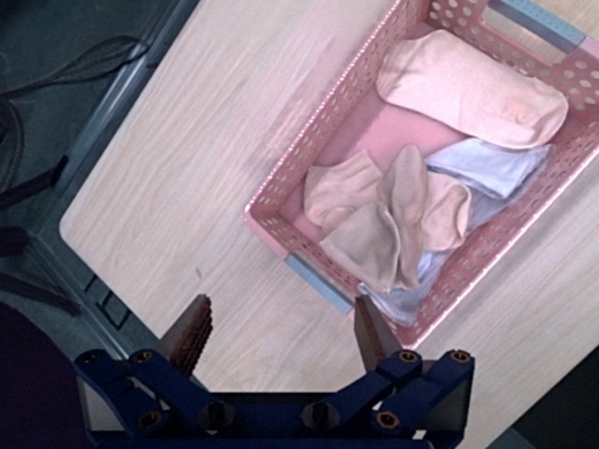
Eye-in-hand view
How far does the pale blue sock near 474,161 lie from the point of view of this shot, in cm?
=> around 34.7 centimeters
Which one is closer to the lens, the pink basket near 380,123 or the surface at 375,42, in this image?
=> the surface at 375,42
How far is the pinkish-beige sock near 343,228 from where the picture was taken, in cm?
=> around 34.4 centimeters
